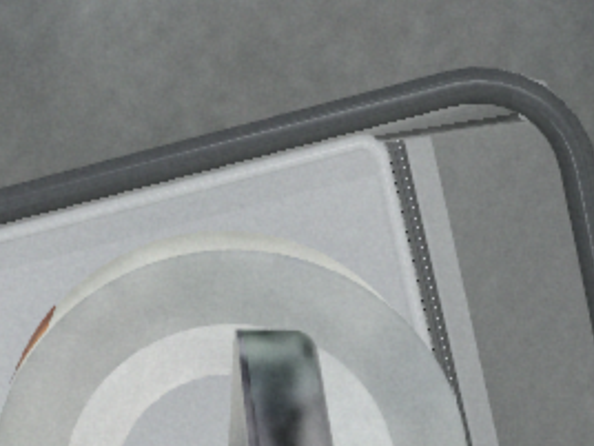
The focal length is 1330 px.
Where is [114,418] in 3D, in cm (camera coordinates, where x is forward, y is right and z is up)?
(14.5, -2.0, -2.1)

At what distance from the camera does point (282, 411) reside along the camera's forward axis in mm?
102

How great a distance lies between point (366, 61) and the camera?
0.547 feet

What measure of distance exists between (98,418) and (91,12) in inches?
1.97

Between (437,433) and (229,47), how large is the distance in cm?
5.3

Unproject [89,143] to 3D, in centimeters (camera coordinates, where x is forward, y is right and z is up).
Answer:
(16.3, -2.5, 1.0)

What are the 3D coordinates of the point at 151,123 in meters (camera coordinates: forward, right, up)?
(0.164, -0.018, 0.012)

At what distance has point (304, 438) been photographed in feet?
0.33

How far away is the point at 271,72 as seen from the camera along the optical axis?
6.53 inches

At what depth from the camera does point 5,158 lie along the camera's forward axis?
0.533 feet

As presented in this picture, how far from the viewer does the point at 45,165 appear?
0.16m

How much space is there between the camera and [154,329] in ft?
0.47

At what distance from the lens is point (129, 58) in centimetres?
16.3

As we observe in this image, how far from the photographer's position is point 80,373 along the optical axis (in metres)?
0.14
